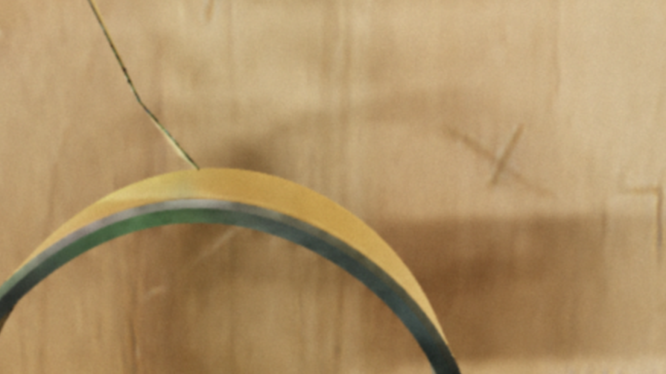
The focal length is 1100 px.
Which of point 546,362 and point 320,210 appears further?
point 546,362

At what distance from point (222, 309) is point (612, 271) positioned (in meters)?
0.078

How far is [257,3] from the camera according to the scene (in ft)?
0.689

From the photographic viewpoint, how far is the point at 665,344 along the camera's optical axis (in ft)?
0.749

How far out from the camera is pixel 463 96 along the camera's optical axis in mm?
216

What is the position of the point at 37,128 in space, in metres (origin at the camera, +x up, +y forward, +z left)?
(0.011, 0.211, 0.057)

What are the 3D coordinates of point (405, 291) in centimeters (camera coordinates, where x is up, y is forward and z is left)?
(-1.4, 15.2, -1.0)

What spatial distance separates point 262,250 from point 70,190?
40 millimetres

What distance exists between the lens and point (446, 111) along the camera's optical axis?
216 mm

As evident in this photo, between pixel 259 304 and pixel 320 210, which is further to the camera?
pixel 259 304

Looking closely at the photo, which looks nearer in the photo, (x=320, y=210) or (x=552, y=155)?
(x=320, y=210)

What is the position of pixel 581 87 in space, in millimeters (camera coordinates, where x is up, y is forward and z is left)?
(19, 218, -48)

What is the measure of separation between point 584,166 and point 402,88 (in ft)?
0.128

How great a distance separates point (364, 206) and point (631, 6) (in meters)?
0.063

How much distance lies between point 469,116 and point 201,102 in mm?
52

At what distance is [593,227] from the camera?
0.731 feet

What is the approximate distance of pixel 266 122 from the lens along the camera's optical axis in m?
0.214

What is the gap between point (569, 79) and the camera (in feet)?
0.713

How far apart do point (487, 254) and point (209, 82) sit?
0.065 metres

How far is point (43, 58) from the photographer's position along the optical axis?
8.21 inches

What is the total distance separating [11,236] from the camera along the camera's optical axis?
21.4cm
